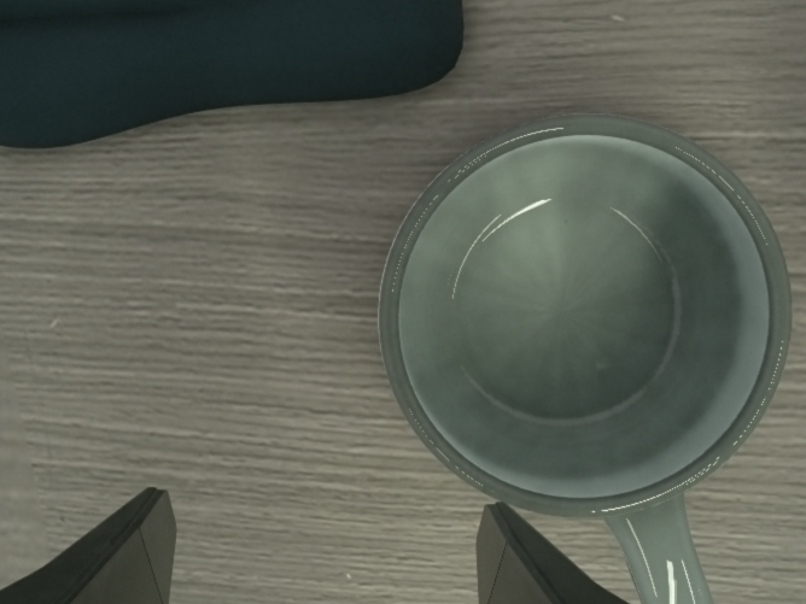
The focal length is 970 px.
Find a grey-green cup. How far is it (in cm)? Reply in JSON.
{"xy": [669, 291], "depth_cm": 26.5}
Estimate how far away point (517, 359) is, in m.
0.273
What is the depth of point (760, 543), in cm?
28.2
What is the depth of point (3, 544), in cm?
31.8
